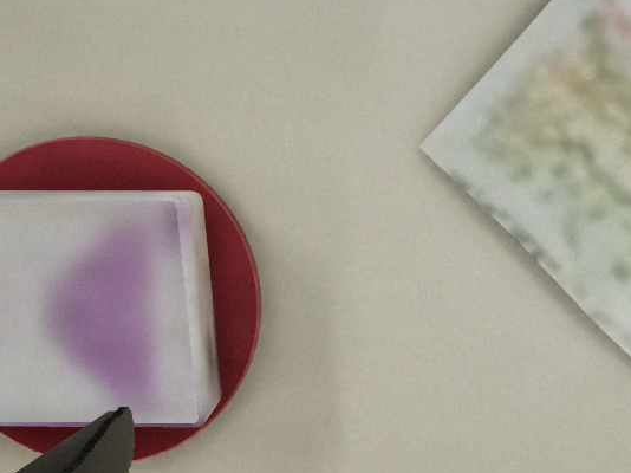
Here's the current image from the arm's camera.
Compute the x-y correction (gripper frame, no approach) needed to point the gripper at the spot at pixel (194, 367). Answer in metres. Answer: 0.051 m to the left / 0.037 m down.
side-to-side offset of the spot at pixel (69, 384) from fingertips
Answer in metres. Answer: 0.082 m to the left.
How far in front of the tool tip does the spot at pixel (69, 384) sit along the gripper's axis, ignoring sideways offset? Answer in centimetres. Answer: 8.1 cm.
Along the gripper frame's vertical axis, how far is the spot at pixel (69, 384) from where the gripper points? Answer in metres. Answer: 0.042 m down.
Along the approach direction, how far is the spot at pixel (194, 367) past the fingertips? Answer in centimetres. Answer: 8.2 cm.
